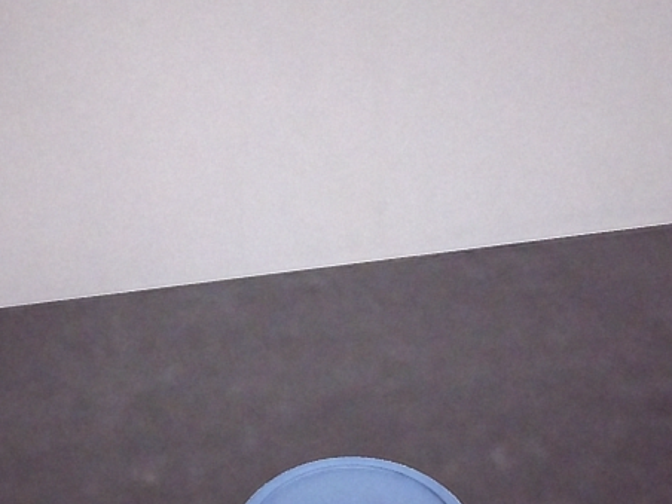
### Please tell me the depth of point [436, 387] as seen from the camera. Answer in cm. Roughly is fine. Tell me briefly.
The depth is 42 cm.

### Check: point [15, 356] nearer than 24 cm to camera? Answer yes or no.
No

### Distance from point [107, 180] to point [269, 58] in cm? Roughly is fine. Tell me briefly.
My estimate is 12 cm.

